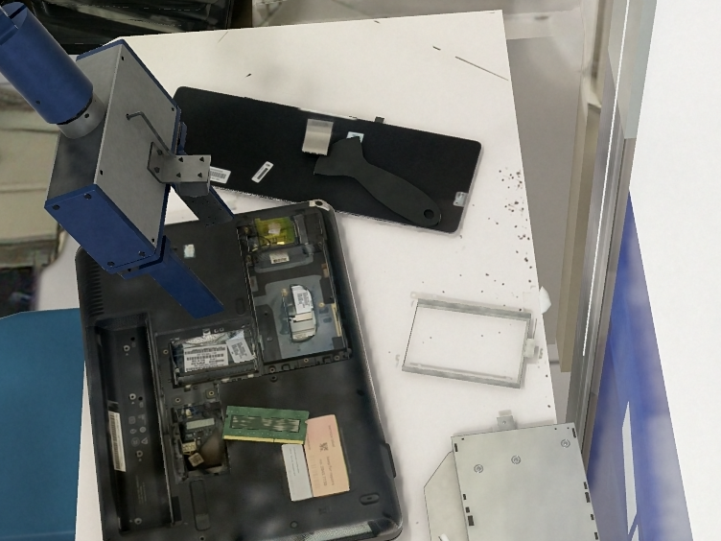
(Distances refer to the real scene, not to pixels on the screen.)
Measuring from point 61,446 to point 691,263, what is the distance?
0.965m

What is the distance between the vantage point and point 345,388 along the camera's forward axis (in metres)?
1.200

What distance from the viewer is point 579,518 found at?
1149 mm

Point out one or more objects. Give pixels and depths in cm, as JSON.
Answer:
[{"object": "black plastic scraper", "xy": [397, 195], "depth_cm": 133.2}, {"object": "green ram module", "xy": [256, 431], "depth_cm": 117.9}]

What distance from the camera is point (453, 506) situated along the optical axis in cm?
116.8

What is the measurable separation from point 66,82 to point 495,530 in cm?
46.0

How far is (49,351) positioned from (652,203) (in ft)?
3.063

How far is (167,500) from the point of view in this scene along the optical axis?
1.172 m

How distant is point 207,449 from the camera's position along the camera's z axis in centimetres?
118.9

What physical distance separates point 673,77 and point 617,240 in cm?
25.3

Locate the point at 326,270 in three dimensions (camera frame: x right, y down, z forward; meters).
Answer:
(-0.029, 0.000, 1.279)

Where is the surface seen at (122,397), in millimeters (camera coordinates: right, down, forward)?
(-193, 103, 1224)

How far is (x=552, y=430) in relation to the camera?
3.911ft

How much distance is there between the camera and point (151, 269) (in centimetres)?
110.8

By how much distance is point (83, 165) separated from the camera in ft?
3.473

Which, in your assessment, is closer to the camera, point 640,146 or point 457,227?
point 640,146

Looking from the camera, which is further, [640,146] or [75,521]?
[75,521]
